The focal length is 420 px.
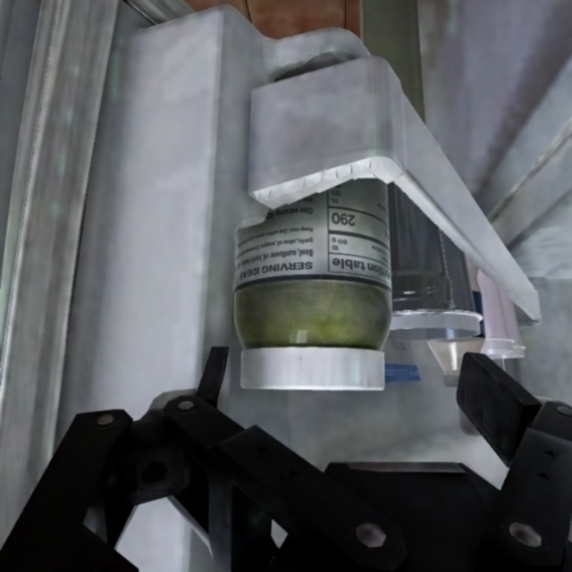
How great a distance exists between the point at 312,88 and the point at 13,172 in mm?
128

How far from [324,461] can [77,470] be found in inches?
10.77

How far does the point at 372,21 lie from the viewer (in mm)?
1071

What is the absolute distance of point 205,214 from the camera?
0.554ft

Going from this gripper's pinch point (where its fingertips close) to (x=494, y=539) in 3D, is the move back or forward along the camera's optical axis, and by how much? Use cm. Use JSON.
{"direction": "back", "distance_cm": 10.1}

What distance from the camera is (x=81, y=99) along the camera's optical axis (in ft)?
0.596

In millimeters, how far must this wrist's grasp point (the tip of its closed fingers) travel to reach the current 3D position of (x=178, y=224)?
85

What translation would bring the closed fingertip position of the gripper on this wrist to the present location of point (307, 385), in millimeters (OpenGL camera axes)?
(-12, -16, -17)

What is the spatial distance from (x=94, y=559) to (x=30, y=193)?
0.454 ft

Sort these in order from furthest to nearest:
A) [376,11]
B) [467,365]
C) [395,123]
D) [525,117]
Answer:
[376,11]
[525,117]
[395,123]
[467,365]

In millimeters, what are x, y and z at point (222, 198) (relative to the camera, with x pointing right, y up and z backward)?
(-26, 36, -175)

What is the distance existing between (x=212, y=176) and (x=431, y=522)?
0.141 meters

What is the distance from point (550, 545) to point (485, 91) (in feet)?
1.824

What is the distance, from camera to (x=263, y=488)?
0.255 ft

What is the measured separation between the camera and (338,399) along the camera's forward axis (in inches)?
14.05

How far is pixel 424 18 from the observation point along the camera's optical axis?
2.852 feet

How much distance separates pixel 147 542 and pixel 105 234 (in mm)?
123

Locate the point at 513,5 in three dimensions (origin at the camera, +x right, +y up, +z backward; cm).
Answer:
(22.7, 28.0, -42.3)

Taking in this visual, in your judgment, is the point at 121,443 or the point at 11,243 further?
the point at 11,243

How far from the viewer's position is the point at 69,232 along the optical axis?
0.560 feet

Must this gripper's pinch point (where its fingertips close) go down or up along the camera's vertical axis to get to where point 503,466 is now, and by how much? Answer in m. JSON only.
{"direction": "down", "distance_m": 0.145}

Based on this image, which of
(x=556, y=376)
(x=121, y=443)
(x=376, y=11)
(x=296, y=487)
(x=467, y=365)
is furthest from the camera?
(x=376, y=11)

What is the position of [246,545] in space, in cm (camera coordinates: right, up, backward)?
(-0.9, -5.7, -9.3)

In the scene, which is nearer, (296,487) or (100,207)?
(296,487)

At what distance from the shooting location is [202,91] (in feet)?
0.600

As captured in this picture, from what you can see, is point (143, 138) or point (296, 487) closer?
point (296, 487)

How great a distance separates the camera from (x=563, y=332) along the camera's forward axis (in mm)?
717
